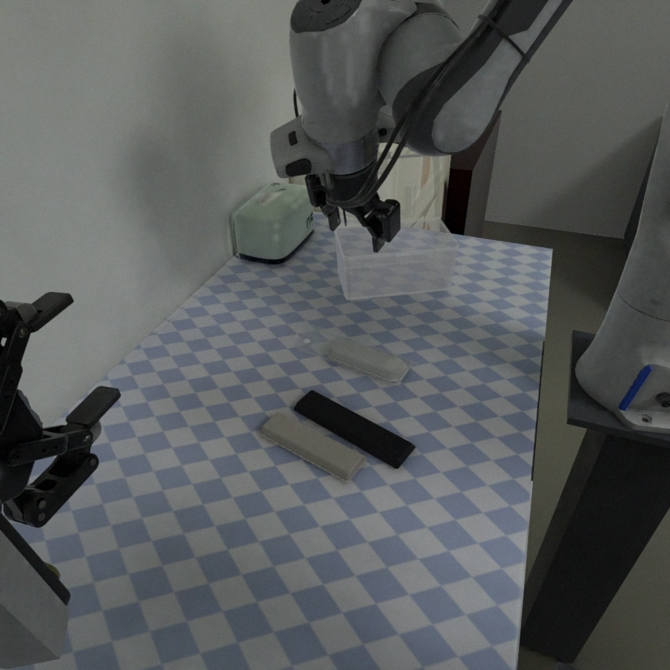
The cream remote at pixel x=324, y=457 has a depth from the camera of 0.621 m.
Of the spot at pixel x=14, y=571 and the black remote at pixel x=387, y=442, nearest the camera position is the spot at pixel x=14, y=571.
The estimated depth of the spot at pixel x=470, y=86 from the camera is 0.459 m.
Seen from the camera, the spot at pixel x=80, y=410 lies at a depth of 0.379 m.
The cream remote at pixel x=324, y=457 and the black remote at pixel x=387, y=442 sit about 0.080 m from each other.
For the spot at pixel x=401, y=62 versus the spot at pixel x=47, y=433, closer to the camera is the spot at pixel x=47, y=433.
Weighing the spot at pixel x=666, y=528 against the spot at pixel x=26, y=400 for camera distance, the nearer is the spot at pixel x=26, y=400.
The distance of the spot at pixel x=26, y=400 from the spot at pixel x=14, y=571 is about 0.124 m.
